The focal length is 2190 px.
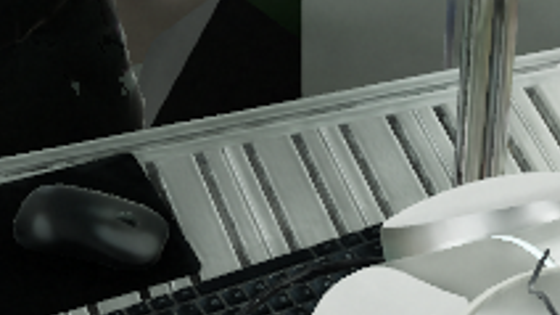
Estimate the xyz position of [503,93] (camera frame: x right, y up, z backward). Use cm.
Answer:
(15.9, 4.5, -155.4)

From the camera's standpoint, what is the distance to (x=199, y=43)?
2.753 meters

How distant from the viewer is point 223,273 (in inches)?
64.05

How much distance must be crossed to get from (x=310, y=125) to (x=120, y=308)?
0.251 m

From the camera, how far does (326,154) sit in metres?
1.730

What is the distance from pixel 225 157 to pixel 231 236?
0.083 meters

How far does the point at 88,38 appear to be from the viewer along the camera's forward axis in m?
2.012

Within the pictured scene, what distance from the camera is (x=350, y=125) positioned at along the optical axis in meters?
1.757

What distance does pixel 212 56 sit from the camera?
2.773m

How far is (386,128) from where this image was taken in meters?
1.754

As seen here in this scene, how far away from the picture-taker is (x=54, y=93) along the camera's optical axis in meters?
2.021

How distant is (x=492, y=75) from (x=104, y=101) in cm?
60.0

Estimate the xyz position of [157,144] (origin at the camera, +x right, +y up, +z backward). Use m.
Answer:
(-0.098, 0.011, -1.753)

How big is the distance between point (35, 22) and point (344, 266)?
0.937m

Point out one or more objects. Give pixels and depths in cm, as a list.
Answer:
- black mouse (101, 215): 162.3 cm
